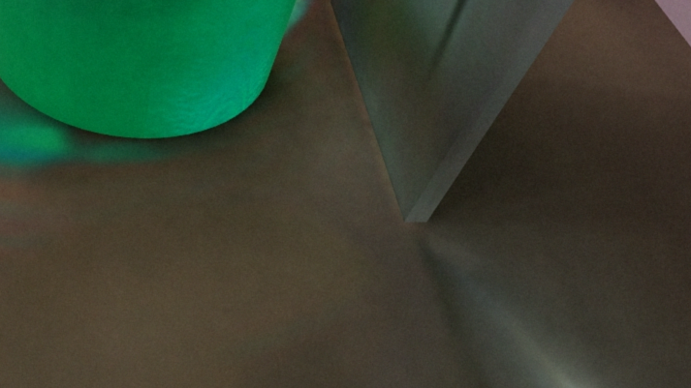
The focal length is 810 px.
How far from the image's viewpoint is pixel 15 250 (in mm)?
416

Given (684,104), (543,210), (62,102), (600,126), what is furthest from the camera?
(684,104)

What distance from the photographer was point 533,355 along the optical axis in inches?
18.02

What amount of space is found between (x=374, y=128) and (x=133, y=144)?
0.529 feet

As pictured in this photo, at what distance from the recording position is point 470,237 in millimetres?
506

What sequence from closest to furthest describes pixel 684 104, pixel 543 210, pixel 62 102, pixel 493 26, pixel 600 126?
pixel 493 26, pixel 62 102, pixel 543 210, pixel 600 126, pixel 684 104

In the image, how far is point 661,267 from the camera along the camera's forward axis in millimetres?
532

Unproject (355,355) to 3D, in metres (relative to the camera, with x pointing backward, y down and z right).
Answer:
(-0.427, 0.084, 0.005)

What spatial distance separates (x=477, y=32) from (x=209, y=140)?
183 mm

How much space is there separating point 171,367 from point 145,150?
0.147 metres

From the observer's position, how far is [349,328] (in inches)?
17.23

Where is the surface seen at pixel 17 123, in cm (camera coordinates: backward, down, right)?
(-47.3, -4.2, -19.4)

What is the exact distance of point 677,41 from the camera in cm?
73.7

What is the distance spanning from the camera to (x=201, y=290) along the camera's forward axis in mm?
429

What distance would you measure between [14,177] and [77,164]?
35 mm

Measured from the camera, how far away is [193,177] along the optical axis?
1.576ft

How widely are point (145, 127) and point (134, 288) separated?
0.110m

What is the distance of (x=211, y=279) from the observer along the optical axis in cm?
43.6

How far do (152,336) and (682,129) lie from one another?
45.0cm

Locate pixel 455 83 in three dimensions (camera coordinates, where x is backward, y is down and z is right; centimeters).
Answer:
(-43.8, -6.0, 5.9)

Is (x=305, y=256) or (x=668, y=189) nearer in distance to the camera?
(x=305, y=256)

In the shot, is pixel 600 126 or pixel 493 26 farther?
pixel 600 126

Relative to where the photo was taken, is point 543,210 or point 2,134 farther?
point 543,210
